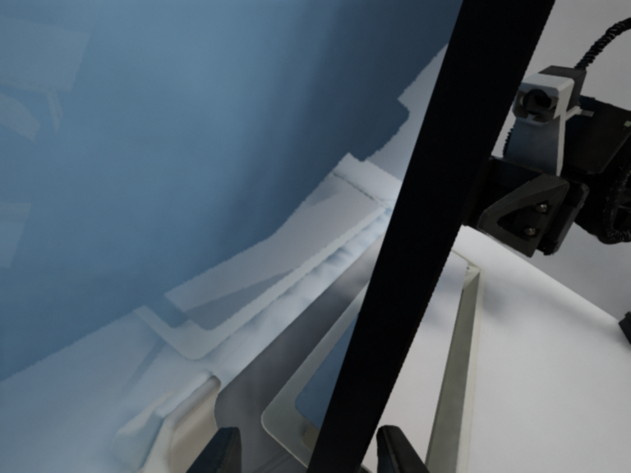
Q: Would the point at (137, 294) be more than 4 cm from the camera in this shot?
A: yep
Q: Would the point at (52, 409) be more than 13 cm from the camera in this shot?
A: nope
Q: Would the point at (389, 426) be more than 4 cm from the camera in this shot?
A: yep
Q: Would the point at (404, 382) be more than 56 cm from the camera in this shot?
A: nope
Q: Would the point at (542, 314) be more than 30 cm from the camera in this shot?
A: yep
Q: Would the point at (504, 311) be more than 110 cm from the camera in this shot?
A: nope
